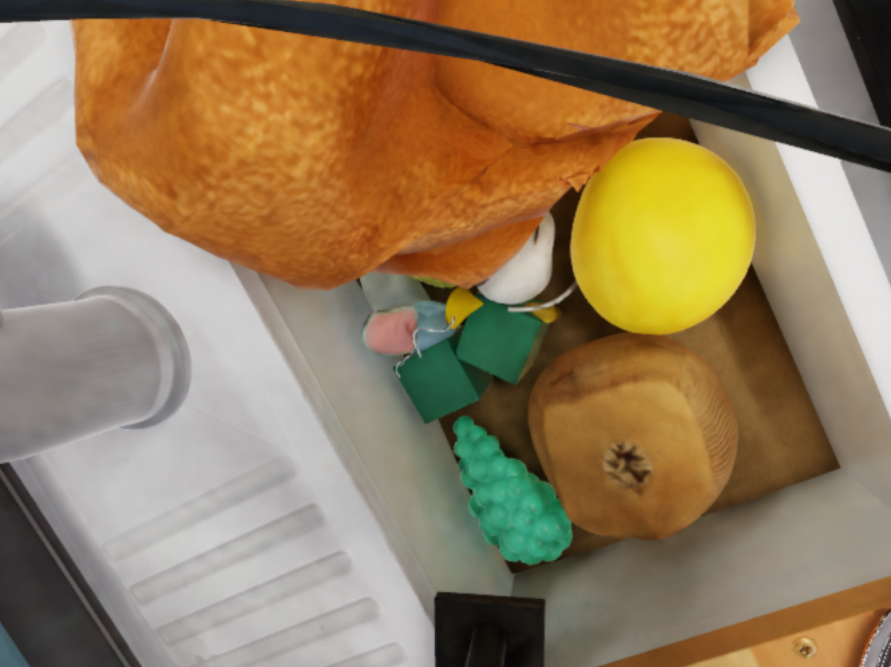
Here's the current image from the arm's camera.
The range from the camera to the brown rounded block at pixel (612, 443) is 7.8 inches.
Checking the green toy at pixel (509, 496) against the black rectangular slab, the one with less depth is the black rectangular slab.
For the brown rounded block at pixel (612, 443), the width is 2.8 inches.
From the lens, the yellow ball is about 6.9 inches away.
